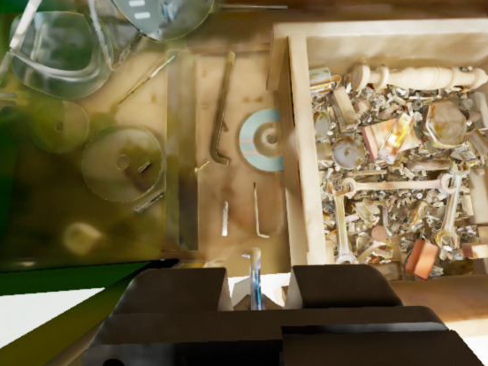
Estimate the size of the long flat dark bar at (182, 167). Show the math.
Real size ≈ 30.7 cm
Endpoints: (182, 51), (182, 250)
Size in the image = 250 − 51 = 199 px
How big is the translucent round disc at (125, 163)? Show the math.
Real size ≈ 11.8 cm
Endpoints: (81, 163), (162, 163)
Size in the image = 162 − 81 = 81 px
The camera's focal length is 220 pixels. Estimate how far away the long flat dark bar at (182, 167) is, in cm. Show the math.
Depth = focal length × real size ÷ size in the image = 220 × 30.7 ÷ 199 = 33.9 cm
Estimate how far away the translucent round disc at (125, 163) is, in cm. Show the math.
Depth = focal length × real size ÷ size in the image = 220 × 11.8 ÷ 81 = 32.0 cm
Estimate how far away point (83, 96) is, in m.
0.337
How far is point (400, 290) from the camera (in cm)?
27.8
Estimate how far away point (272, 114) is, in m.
0.344
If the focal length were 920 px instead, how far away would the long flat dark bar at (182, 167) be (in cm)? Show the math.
Depth = focal length × real size ÷ size in the image = 920 × 30.7 ÷ 199 = 141.9 cm
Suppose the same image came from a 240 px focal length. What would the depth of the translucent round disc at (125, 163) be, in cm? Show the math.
Depth = focal length × real size ÷ size in the image = 240 × 11.8 ÷ 81 = 35.0 cm
